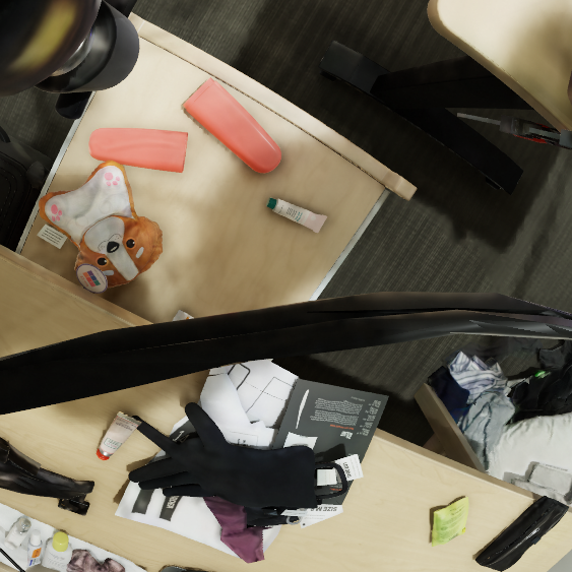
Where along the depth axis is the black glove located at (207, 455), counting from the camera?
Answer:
49.9 centimeters.
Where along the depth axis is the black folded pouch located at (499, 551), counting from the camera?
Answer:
66.6 centimeters.
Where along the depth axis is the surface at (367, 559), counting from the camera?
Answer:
65.5 centimeters.
